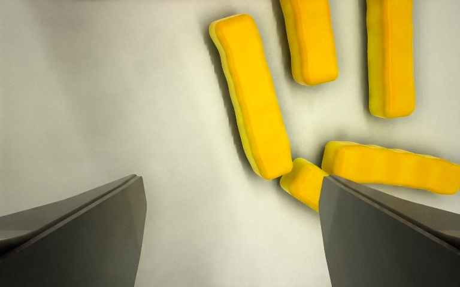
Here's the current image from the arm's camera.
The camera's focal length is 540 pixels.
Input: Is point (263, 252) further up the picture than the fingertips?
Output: No
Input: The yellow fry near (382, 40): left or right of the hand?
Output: Right
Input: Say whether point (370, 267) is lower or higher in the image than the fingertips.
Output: Lower
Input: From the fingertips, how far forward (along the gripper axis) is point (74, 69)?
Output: Around 47 millimetres
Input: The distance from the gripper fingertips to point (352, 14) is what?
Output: Around 87 millimetres
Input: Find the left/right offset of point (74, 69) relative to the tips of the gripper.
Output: Left: 47 millimetres
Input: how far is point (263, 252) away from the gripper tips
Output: Around 67 millimetres
